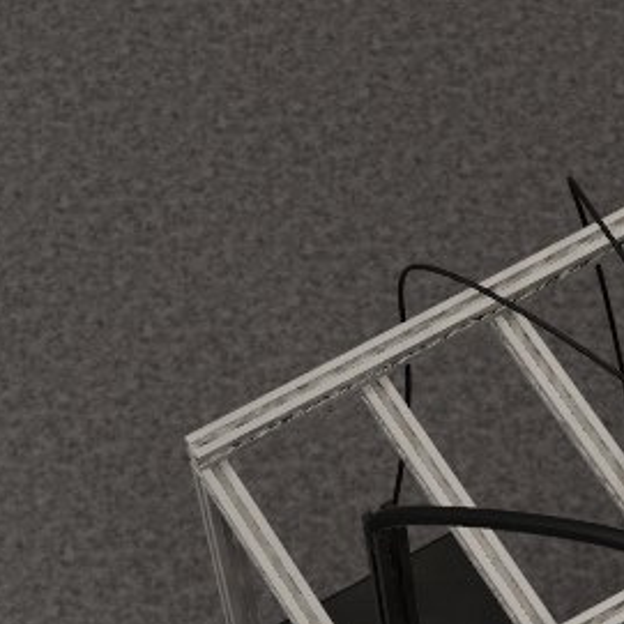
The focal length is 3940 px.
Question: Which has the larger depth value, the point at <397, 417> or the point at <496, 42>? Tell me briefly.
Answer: The point at <496, 42>, it's more distant.

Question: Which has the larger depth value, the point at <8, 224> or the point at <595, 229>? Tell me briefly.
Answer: The point at <8, 224>, it's more distant.

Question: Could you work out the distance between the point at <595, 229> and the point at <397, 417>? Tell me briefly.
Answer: It's about 0.19 meters.

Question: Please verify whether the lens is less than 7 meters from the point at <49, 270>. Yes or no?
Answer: yes

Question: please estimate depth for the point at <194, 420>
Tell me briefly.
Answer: The camera is 3.37 meters from the point at <194, 420>.

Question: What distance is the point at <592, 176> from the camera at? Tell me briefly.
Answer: I'd estimate 3.47 meters.

